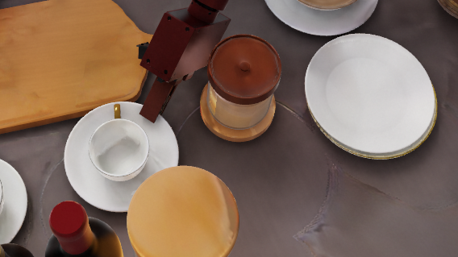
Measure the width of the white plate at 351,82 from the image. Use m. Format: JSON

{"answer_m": 0.177}

